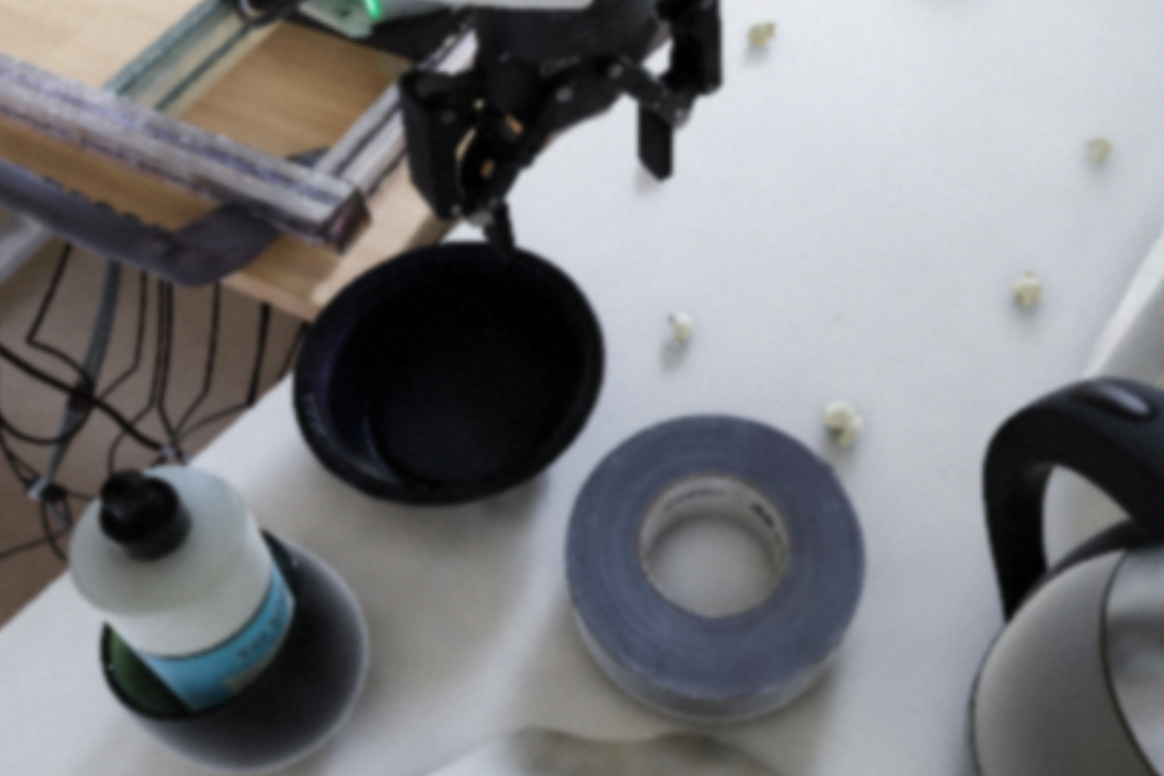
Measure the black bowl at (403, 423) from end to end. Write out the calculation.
Real size ≈ 18.0 cm
Edge pixels: (293, 375), (603, 375)
Apparent size = 603 - 293 = 310 px
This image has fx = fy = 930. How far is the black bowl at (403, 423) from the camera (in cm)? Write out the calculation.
Depth = focal length · real size / apparent size = 930 · 18.0 / 310 = 54.0 cm
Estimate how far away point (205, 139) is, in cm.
67.7
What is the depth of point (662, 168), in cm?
46.4
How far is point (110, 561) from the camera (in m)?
0.33
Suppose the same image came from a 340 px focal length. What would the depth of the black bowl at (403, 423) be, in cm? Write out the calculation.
Depth = focal length · real size / apparent size = 340 · 18.0 / 310 = 19.7 cm
